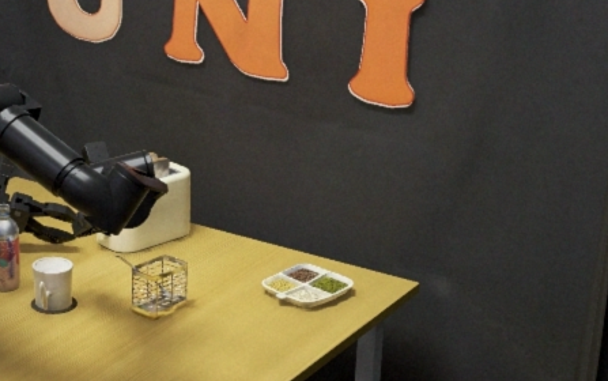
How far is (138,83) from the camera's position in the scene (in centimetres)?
369.5

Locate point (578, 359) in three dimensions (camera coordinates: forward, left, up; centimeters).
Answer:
(174.3, -33.1, -20.4)

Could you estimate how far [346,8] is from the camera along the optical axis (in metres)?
3.318

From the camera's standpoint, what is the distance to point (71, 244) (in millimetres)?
3450

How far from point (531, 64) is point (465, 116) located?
0.207 m

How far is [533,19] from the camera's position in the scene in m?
3.091

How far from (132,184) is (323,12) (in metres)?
0.971

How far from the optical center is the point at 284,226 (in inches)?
141.19

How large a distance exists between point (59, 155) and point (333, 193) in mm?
1073

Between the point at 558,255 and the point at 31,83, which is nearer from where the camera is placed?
the point at 558,255

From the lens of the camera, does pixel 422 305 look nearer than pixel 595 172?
No

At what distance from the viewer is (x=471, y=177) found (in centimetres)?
328.9

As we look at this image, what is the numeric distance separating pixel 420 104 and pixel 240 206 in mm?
594

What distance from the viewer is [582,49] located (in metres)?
3.062

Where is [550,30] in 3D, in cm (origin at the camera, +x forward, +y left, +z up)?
(308.4, -52.3, 34.0)

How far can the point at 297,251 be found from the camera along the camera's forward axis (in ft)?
11.405

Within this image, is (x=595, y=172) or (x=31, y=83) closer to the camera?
(x=595, y=172)
